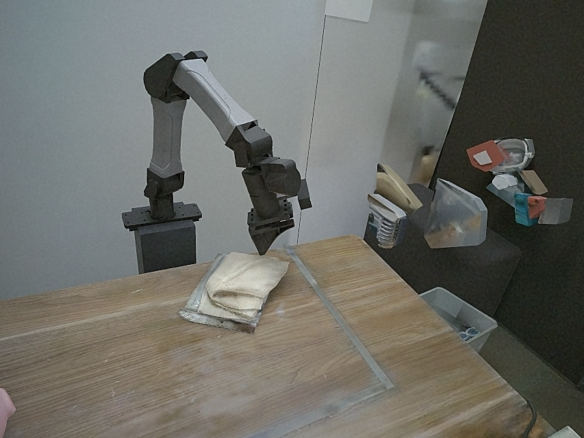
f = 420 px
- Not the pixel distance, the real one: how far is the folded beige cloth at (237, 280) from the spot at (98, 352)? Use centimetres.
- About 28.1 cm.
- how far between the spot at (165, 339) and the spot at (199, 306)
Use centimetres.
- About 9.3 cm.
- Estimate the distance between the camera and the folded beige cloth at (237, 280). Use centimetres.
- About 87.4 cm.
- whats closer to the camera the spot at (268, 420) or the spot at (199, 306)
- The spot at (268, 420).
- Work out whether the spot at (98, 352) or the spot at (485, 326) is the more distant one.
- The spot at (485, 326).
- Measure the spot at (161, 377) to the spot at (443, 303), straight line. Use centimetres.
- About 148.9 cm.
